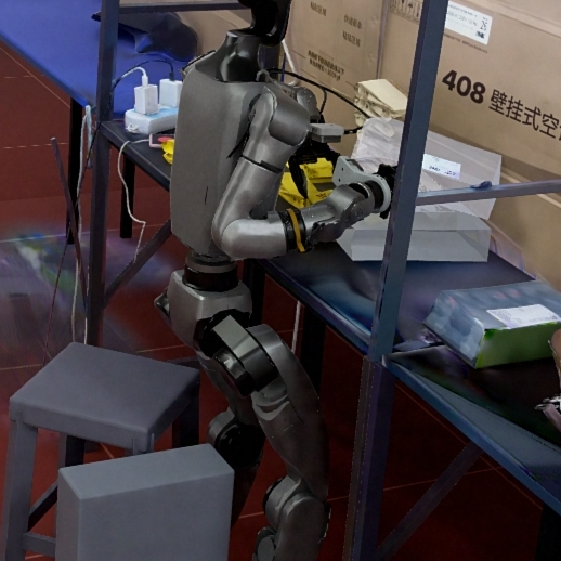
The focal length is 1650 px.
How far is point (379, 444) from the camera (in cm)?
249.1
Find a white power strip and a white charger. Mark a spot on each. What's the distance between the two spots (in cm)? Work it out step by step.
White power strip: at (142, 126), depth ≈ 333.3 cm
White charger: at (149, 104), depth ≈ 334.6 cm
Offset in the image plane ≈ 4.7 cm
Depth offset = 334.6 − 333.3 = 1.3 cm
Straight-line distance = √(offset in the image plane² + depth offset²) = √(4.7² + 1.3²) = 4.9 cm
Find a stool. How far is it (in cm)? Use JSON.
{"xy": [152, 389], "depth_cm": 301.1}
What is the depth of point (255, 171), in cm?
248.6
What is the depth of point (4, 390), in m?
3.916
